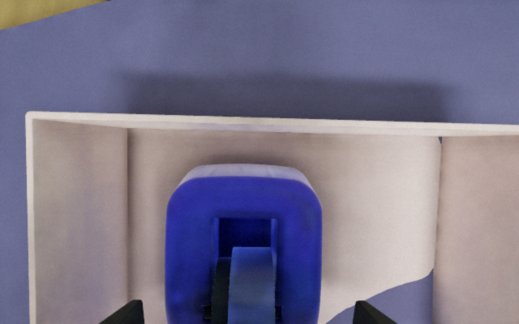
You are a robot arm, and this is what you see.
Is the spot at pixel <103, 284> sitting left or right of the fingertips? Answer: From what I can see, left.
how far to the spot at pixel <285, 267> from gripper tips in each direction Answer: The spot at pixel <285, 267> is 1.1 cm to the right, 1.4 cm up and 0.5 cm forward.
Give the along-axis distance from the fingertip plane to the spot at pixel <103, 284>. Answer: About 2.6 cm along the axis.
